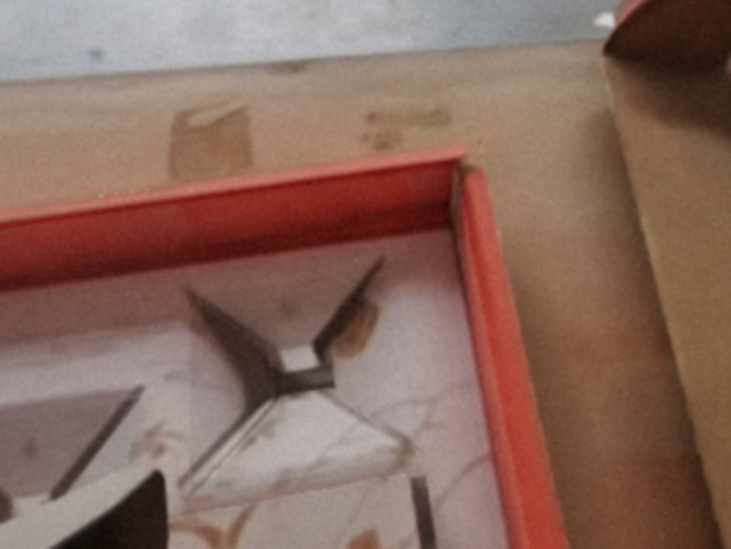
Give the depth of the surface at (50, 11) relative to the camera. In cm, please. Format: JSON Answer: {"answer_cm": 165.9}
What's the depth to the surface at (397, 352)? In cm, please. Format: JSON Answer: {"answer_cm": 37.6}
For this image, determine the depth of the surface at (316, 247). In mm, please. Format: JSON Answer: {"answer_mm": 407}
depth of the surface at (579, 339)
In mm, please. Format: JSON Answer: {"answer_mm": 412}
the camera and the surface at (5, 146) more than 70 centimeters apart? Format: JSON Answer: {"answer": false}
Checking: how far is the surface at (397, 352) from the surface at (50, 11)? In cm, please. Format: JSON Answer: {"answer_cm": 147.8}
